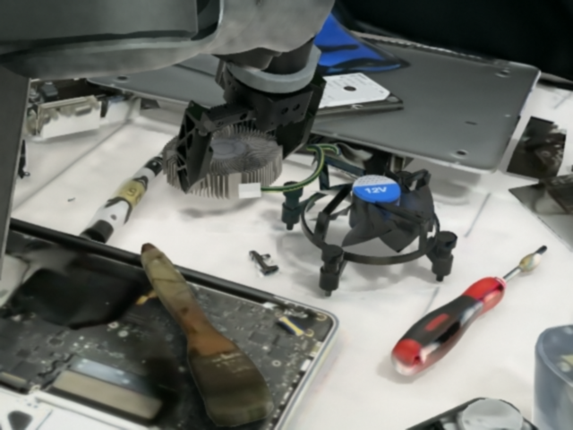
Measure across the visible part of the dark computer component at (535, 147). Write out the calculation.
True size ≈ 3.7 cm
Endpoints: (517, 143), (563, 154)
Size in pixels = sqrt((563 - 517)^2 + (154 - 143)^2) = 47 px
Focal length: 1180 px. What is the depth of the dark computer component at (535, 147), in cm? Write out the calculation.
Depth = focal length * true size / size in pixels = 1180 * 3.7 / 47 = 92.9 cm
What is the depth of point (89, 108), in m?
0.94
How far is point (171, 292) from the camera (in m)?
0.74
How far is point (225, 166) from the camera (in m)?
0.85
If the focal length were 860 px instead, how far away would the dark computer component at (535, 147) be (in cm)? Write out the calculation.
Depth = focal length * true size / size in pixels = 860 * 3.7 / 47 = 67.7 cm
